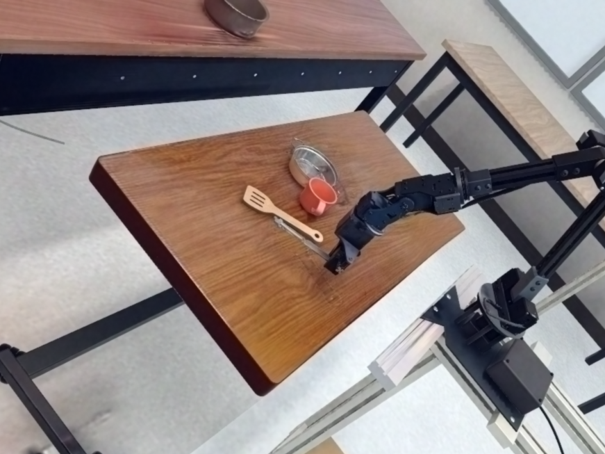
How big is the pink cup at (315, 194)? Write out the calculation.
Actual size ≈ 5.4 cm
Endpoints: (306, 185), (328, 208)
Size in the image = √((328 − 306)² + (208 − 185)²) = 32 px
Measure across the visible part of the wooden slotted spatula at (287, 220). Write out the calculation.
Actual size ≈ 15.0 cm
Endpoints: (244, 192), (320, 243)
Size in the image = √((320 − 244)² + (243 − 192)²) = 92 px
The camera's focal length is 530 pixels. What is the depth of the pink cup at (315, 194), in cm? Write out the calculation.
Distance = focal length × actual size ÷ size in the image = 530 × 5.4 ÷ 32 = 89.4 cm
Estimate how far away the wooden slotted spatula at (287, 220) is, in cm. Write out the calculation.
Distance = focal length × actual size ÷ size in the image = 530 × 15.0 ÷ 92 = 86.4 cm
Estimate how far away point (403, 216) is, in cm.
72.0
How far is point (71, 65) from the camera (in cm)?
80.8
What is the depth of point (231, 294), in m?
0.721
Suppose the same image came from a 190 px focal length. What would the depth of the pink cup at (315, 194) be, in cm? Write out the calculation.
Distance = focal length × actual size ÷ size in the image = 190 × 5.4 ÷ 32 = 32.1 cm
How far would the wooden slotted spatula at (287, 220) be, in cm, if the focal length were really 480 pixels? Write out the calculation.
Distance = focal length × actual size ÷ size in the image = 480 × 15.0 ÷ 92 = 78.3 cm
